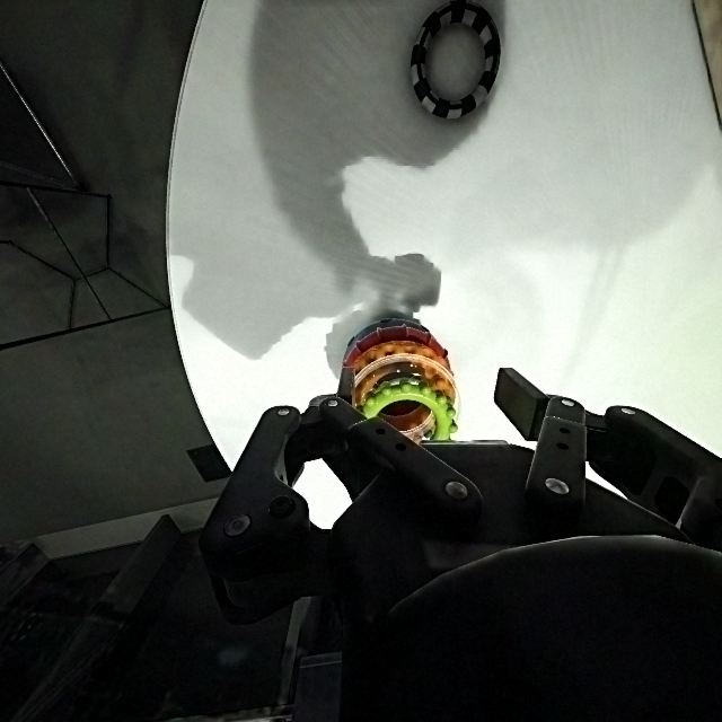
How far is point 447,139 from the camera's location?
0.218 meters

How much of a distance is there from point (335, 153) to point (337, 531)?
0.252 m

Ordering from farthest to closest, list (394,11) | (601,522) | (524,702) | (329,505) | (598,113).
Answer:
(329,505), (598,113), (394,11), (601,522), (524,702)

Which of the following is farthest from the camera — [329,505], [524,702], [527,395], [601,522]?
[329,505]

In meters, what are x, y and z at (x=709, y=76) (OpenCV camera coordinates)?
(0.249, -0.204, 0.205)

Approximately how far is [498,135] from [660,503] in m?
0.250

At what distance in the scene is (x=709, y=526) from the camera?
67mm

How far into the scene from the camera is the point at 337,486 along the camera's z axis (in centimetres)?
34.7

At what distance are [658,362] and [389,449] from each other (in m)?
0.359

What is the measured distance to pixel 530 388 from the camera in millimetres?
130

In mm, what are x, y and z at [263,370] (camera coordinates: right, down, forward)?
(-98, 10, 289)

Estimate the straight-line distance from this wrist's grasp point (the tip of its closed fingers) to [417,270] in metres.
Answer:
0.122

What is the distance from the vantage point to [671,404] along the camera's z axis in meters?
0.308

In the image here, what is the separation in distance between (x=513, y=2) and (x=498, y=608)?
32.0cm

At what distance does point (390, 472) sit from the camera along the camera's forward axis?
79 mm

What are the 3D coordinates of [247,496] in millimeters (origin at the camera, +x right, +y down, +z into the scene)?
(-29, 34, 72)

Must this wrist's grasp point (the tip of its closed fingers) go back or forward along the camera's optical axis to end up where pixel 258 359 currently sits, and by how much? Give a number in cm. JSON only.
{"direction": "forward", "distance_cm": 11.5}

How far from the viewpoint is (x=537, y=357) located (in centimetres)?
28.6

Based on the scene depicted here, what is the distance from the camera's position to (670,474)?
8.8 centimetres

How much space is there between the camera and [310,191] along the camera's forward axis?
0.754 feet

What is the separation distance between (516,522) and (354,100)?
0.888ft

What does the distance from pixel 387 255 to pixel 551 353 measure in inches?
7.45

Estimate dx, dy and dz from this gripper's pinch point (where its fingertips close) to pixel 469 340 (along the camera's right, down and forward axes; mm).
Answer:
(70, -28, 109)

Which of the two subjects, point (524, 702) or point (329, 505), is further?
point (329, 505)

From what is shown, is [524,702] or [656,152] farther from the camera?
[656,152]

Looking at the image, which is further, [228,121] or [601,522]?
[228,121]

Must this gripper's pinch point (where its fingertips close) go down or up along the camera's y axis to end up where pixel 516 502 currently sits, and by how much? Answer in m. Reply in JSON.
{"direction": "down", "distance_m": 0.029}
